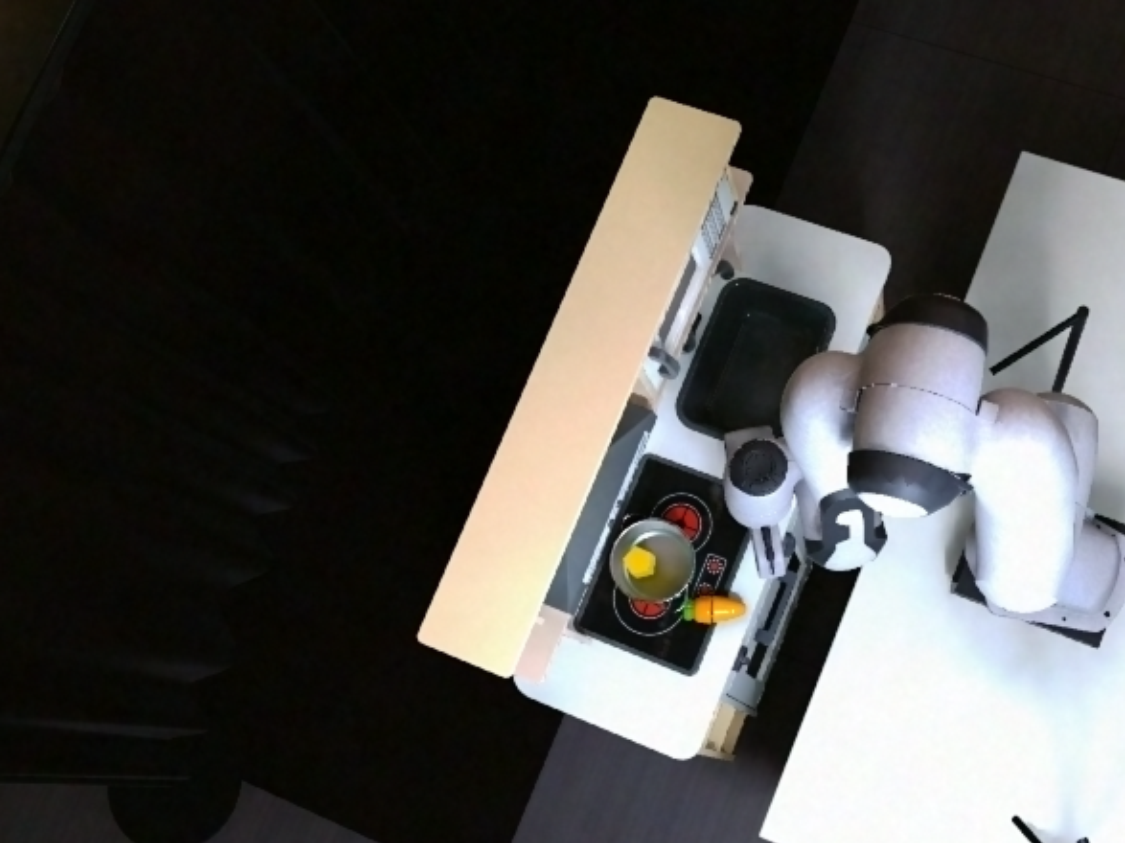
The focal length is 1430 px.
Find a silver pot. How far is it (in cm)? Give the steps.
Position in the image: (664, 581)
Opposite edges: (640, 602), (667, 521)
Size in pixels = sqrt((667 - 640)**2 + (602 - 521)**2) = 85 px
Actual size ~ 12.1 cm
Distance from the camera = focal length * actual size / size in pixels = 1430 * 12.1 / 85 = 203.6 cm
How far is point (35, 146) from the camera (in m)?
1.859
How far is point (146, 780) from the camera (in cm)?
252.7
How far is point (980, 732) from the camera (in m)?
2.030
